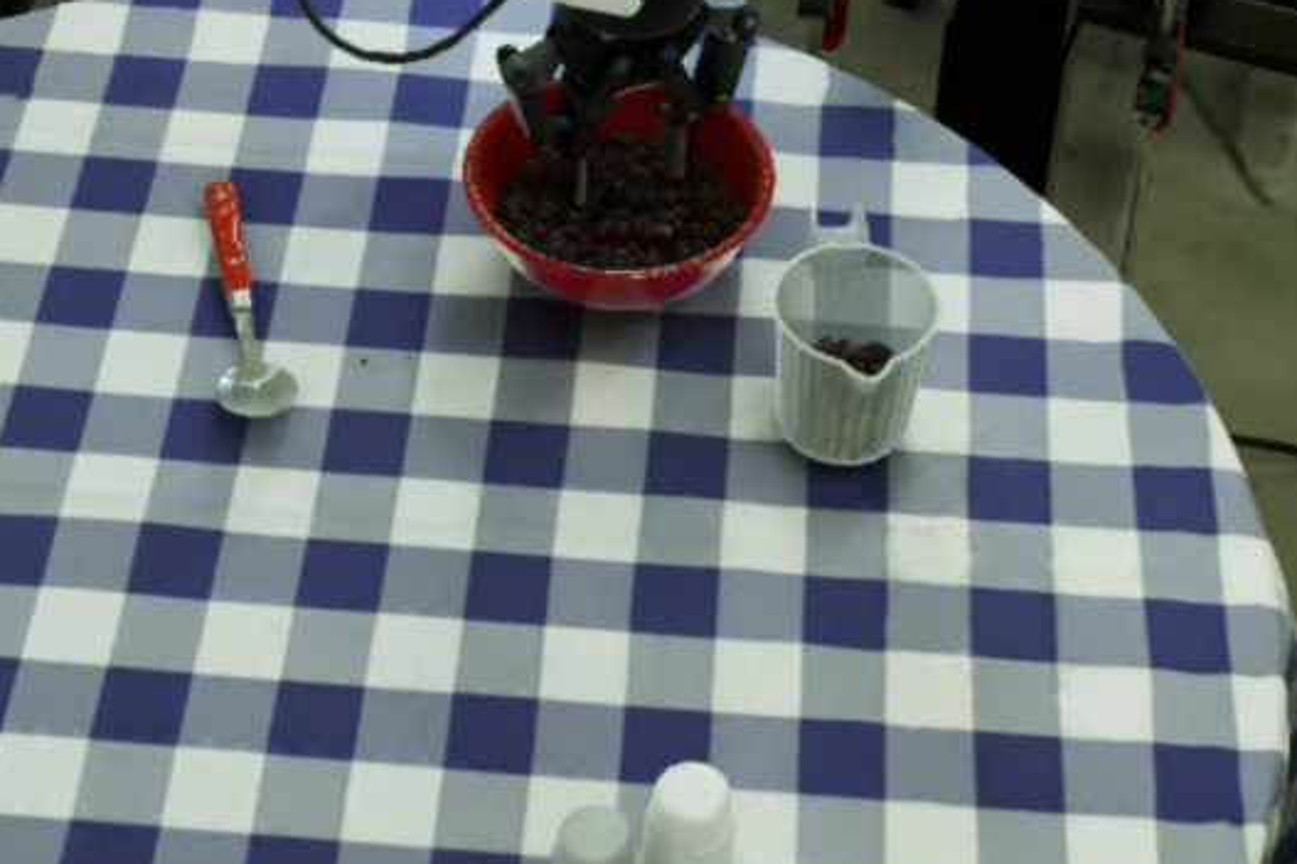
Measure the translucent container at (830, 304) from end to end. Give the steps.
True size ≈ 11.0 cm
Opposite edges: (810, 457), (873, 246)
Apparent size = √((873 − 810)² + (457 − 246)²) = 220 px
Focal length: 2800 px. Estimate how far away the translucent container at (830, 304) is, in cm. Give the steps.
Distance = focal length × true size / apparent size = 2800 × 11.0 / 220 = 140.0 cm
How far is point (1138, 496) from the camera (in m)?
1.402
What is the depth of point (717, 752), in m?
1.292
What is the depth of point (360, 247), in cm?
150.3
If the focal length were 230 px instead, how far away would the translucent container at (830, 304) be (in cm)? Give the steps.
Distance = focal length × true size / apparent size = 230 × 11.0 / 220 = 11.5 cm
